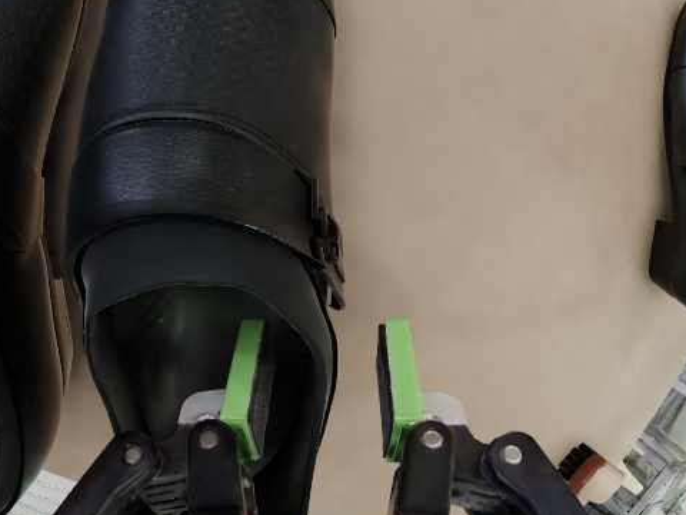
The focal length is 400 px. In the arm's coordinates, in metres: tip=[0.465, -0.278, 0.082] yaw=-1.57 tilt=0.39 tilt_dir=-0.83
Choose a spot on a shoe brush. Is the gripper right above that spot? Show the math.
Shoe brush: pixel (588, 475)
Spot straight below the gripper: (318, 329)
Gap right in the picture ≈ 0.273 m
Gap up in the picture ≈ -0.232 m
Picture right, in the arm's axes = (cos(yaw), sin(yaw)) = (cos(-1.57), sin(-1.57)) = (0.001, -1.000)
Picture up, in the arm's axes = (-sin(yaw), cos(yaw)) = (1.000, 0.001)
Move = gap right × picture right + gap up × picture up = 0.273 × (0.001, -1.000) + (-0.232) × (1.000, 0.001) = (-0.232, -0.273) m
Target = tip + move = (0.465, -0.278) + (-0.232, -0.273) = (0.233, -0.551) m
Length of the move = √((-0.232)² + (-0.273)²) = 0.358 m
Lined up (within 0.02 m)? 0.358 ≥ 0.02, so no
